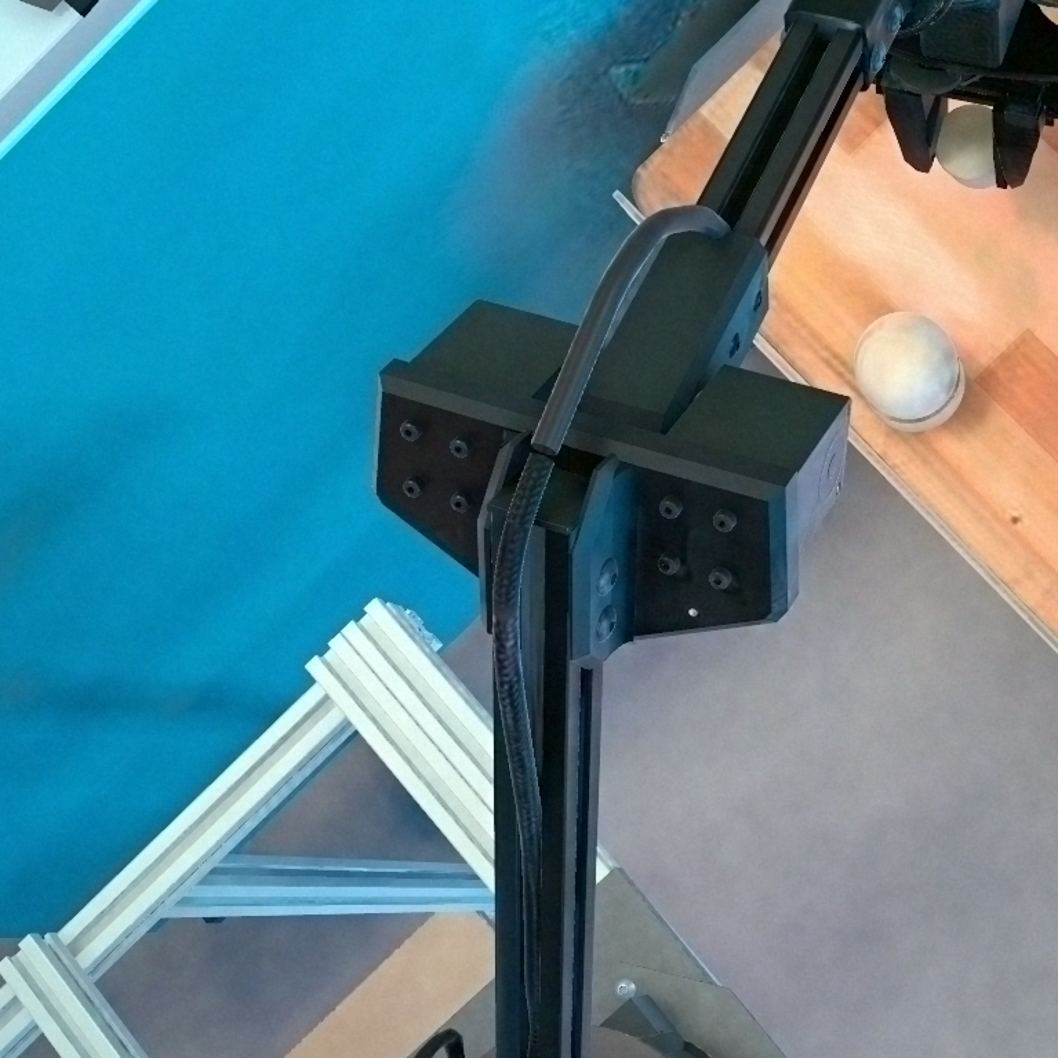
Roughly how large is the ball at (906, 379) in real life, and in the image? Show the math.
Actual size ≈ 4.2 cm
Endpoints: (906, 312), (906, 419)
Size in the image = 419 - 312 = 107 px
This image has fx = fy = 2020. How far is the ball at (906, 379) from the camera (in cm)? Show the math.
Distance = focal length × actual size / size in the image = 2020 × 4.2 / 107 = 79.3 cm
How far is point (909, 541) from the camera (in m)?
1.366
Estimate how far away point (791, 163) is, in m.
0.525
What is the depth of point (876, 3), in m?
0.554
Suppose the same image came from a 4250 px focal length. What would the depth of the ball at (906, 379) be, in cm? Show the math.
Distance = focal length × actual size / size in the image = 4250 × 4.2 / 107 = 166.8 cm
